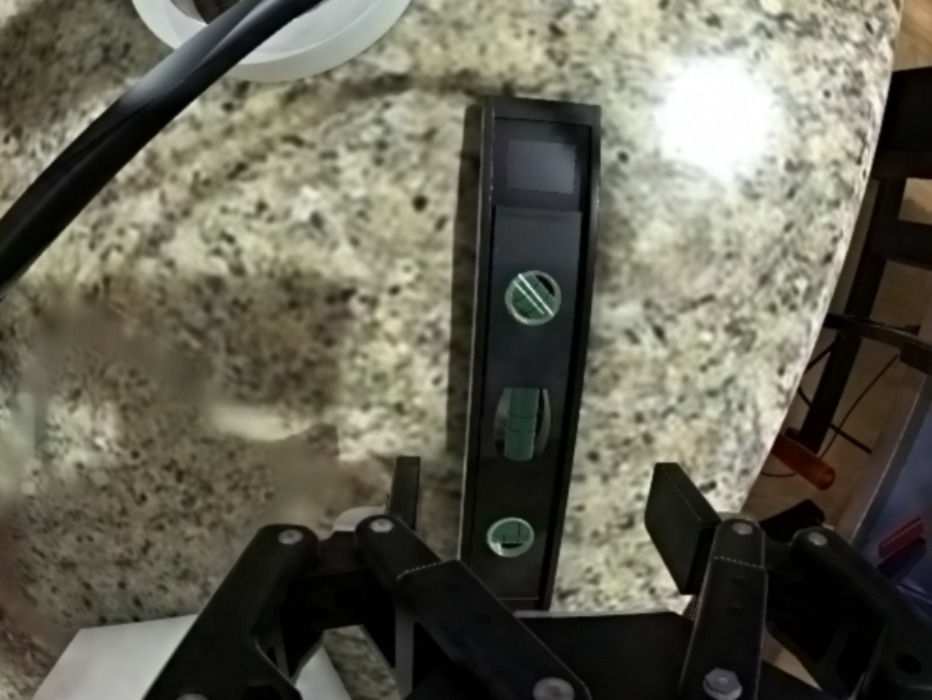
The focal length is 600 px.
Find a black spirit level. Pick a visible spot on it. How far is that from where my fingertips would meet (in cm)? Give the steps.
Where the fingertips would meet: at (535, 478), depth ≈ 17.4 cm
Black spirit level: at (543, 221), depth ≈ 18.6 cm
Forward = object depth − fingertip depth = 18.6 − 17.4 = 1.2 cm
Right of the fingertips ≈ 0.6 cm
Down from the fingertips ≈ -8.1 cm
Straight-line distance = √(forward² + right² + down²) = √(1.2² + 0.6² + (-8.1)²) = 8.2 cm
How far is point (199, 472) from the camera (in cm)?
23.5
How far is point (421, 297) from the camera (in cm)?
21.0
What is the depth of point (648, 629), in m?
0.09
